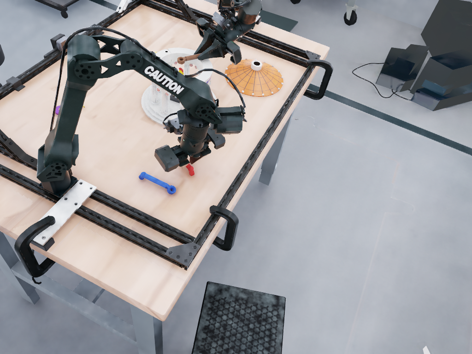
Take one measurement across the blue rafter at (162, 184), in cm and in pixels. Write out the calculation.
Real size ≈ 10.2 cm
Edges: (140, 174), (175, 191)
Size in the image = √((175 - 140)² + (191 - 174)²) = 39 px
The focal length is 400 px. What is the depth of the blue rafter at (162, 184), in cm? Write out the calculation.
Depth = focal length × real size / size in the image = 400 × 10.2 / 39 = 104.6 cm
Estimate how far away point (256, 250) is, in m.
1.911
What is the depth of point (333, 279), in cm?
186.9
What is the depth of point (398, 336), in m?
1.733
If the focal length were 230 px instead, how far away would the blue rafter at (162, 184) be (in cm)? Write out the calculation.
Depth = focal length × real size / size in the image = 230 × 10.2 / 39 = 60.2 cm
